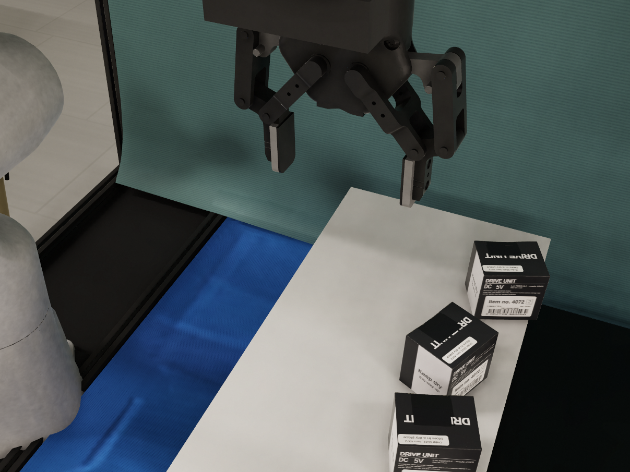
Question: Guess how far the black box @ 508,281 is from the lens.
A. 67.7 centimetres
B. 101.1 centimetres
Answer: A.

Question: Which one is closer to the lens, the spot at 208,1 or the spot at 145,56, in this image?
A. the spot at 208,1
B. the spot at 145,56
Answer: A.

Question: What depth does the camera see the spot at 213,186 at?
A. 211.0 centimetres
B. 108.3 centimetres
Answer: B.

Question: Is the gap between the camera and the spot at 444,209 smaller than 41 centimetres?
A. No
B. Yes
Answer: A.

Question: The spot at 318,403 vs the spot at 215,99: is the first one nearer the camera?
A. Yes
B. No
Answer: A.

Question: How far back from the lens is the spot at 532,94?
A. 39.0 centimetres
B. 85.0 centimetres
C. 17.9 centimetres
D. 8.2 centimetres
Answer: B.

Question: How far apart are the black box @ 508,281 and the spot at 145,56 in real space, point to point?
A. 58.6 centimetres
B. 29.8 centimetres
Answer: A.

